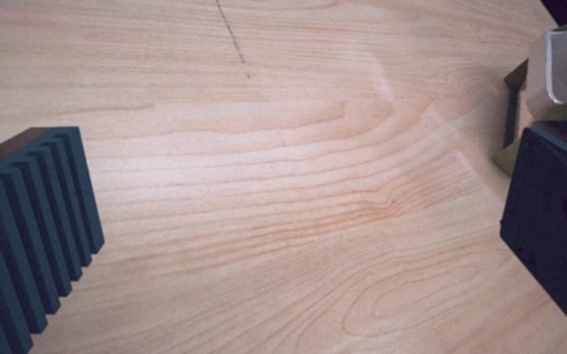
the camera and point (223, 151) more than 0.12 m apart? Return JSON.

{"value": true}

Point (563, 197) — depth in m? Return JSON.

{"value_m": 0.06}

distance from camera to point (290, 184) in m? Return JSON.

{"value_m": 0.23}

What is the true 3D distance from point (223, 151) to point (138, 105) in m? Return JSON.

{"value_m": 0.05}

